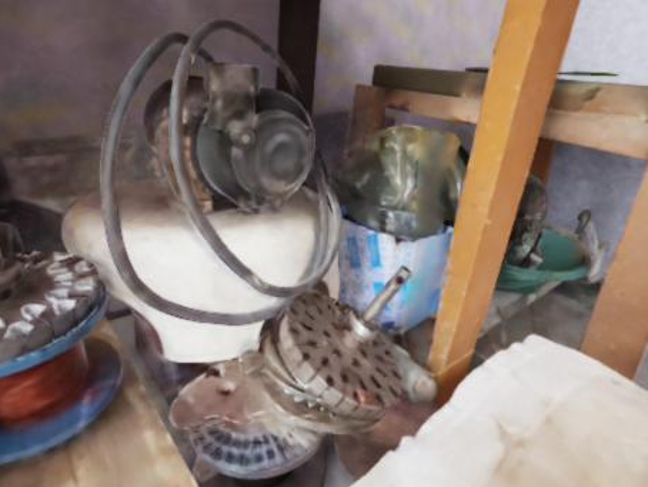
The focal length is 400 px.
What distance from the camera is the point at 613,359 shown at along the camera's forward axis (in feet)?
1.73

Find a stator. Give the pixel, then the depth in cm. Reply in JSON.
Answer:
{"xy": [337, 379], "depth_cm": 38.7}

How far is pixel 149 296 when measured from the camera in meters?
0.34

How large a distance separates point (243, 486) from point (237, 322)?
0.631 ft

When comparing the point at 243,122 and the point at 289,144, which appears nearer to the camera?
the point at 243,122

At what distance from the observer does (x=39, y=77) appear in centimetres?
56.5

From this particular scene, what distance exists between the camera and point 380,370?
43.9cm

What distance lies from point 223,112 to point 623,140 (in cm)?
53.8

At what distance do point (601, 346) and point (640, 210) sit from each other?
0.609 feet

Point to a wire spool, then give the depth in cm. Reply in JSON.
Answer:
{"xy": [12, 429], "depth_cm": 38.3}

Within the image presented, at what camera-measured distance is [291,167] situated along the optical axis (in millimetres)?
439

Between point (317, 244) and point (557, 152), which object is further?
point (557, 152)

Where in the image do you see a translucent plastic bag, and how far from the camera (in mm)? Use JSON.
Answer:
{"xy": [428, 184], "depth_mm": 708}

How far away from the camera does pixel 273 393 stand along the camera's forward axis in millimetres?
402

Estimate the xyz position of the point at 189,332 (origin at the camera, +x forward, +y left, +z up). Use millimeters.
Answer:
(427, 137, -88)

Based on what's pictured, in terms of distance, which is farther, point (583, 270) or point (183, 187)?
point (583, 270)

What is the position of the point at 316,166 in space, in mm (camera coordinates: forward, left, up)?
(487, 9, 96)

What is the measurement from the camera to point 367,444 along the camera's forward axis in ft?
1.49

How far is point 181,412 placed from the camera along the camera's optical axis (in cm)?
45.0

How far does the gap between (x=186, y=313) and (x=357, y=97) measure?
655 mm
